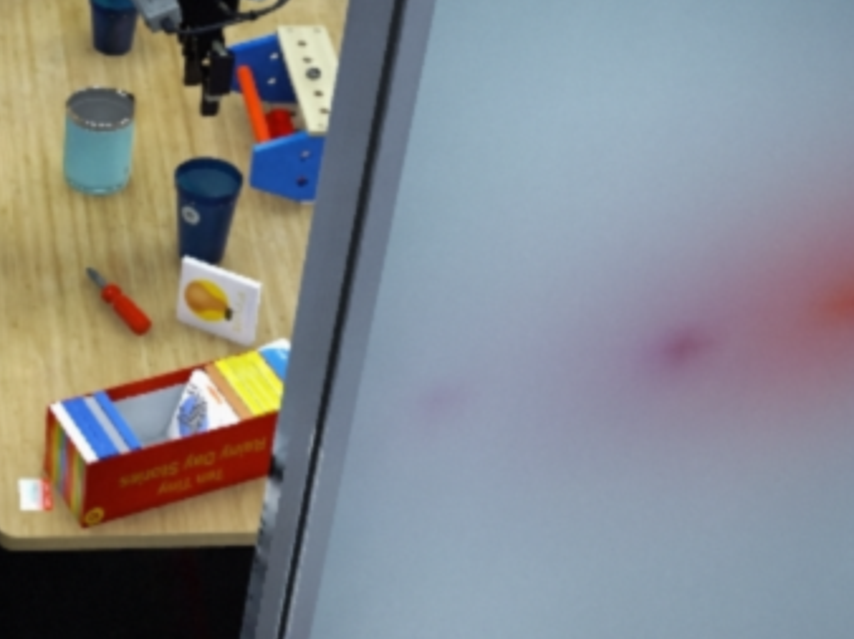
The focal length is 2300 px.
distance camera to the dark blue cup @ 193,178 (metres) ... 2.88
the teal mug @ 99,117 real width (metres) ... 0.09
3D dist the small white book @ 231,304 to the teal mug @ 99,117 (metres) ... 0.40
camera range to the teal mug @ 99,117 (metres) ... 3.00
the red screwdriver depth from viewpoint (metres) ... 2.77
